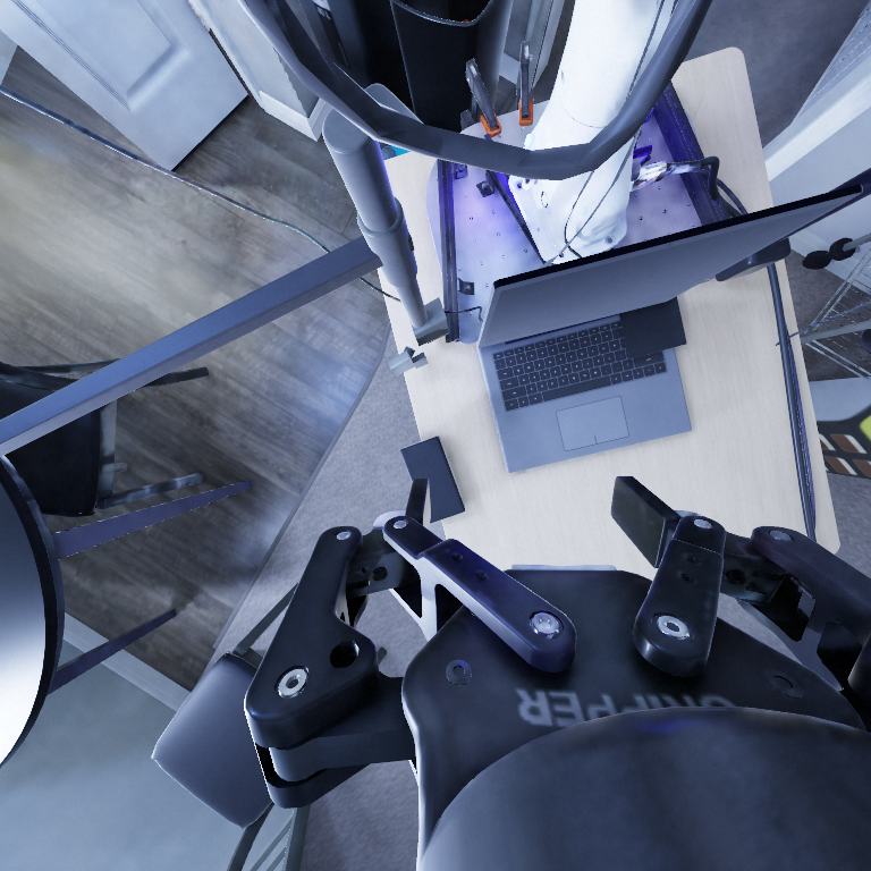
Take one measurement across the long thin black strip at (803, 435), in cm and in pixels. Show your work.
Real size: about 32.5 cm
Edges: (790, 338), (815, 520)
Apparent size = sqrt((815 - 790)^2 + (520 - 338)^2) = 184 px
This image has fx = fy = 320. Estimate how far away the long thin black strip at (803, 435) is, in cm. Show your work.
Distance = focal length * real size / apparent size = 320 * 32.5 / 184 = 56.5 cm
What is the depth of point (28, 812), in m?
1.02
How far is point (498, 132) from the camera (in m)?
0.56
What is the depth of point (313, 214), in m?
1.34
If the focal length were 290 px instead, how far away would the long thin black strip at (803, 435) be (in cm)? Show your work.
Distance = focal length * real size / apparent size = 290 * 32.5 / 184 = 51.2 cm
